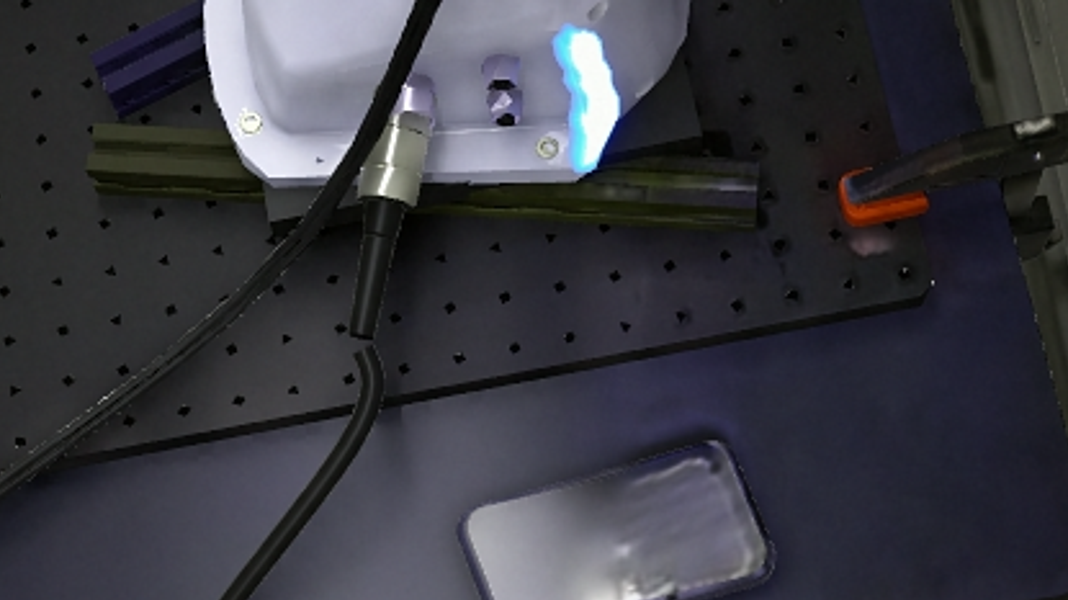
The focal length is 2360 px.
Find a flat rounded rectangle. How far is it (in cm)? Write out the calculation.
Position in the image: (639, 521)
Edges: (476, 584), (756, 506)
Size in the image = √((756 - 476)² + (584 - 506)²) = 291 px
True size ≈ 12.6 cm
Distance = focal length · true size / size in the image = 2360 · 12.6 / 291 = 102.2 cm
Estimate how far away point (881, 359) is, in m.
1.062
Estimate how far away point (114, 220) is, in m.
1.110
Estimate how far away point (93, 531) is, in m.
1.069
